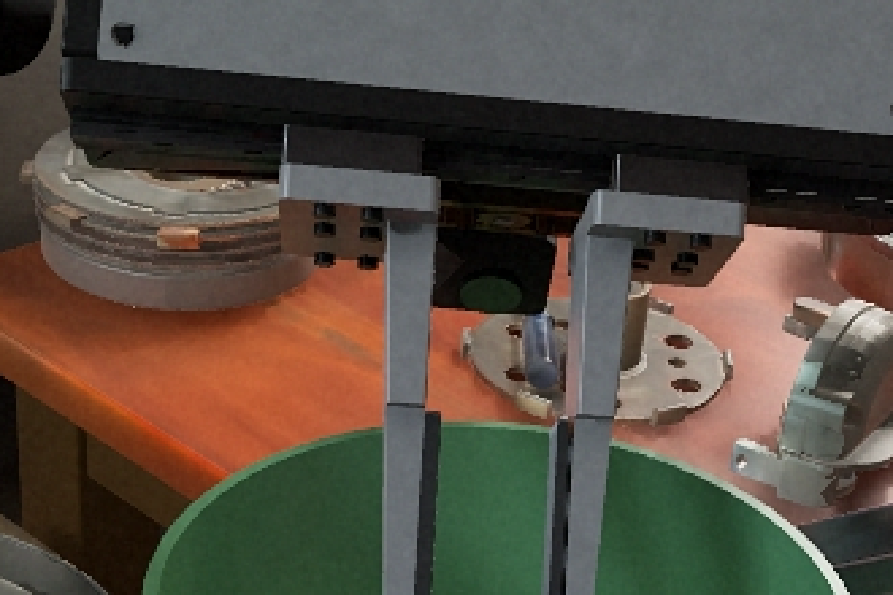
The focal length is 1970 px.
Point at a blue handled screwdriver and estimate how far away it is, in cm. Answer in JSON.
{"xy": [539, 344], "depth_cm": 64.2}
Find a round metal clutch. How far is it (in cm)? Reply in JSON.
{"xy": [120, 187], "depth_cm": 65.6}
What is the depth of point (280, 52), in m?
0.328
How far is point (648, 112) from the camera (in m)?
0.336
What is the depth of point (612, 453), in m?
0.388
